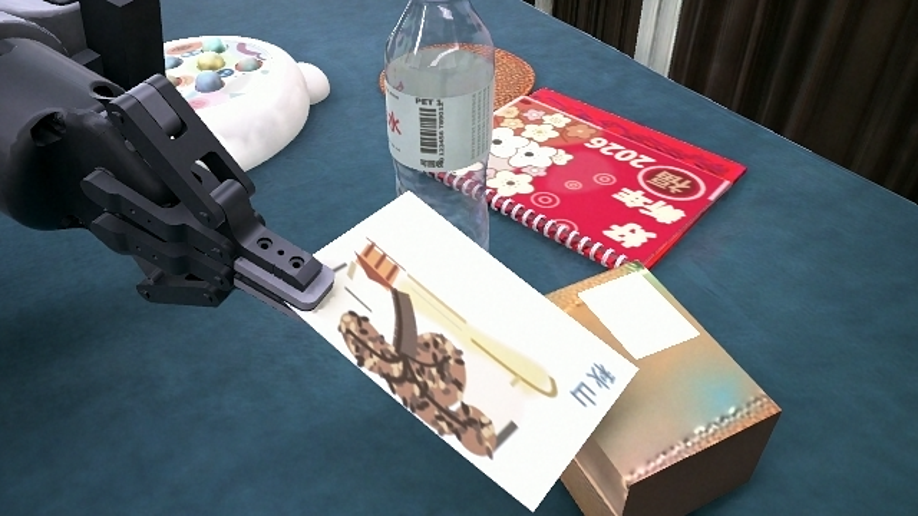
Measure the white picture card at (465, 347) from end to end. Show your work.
True span ≈ 14.0 cm
Opposite edges: (331, 243), (585, 440)
Span in pixels = sqrt((585 - 331)^2 + (440 - 243)^2) = 321 px
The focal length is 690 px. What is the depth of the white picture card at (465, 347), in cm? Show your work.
Distance from the camera = focal length * true span / span in pixels = 690 * 14.0 / 321 = 30.1 cm
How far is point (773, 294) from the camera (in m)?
0.459
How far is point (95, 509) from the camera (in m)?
0.353
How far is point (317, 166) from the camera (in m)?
0.586
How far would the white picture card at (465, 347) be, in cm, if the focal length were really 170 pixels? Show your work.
Distance from the camera = focal length * true span / span in pixels = 170 * 14.0 / 321 = 7.4 cm
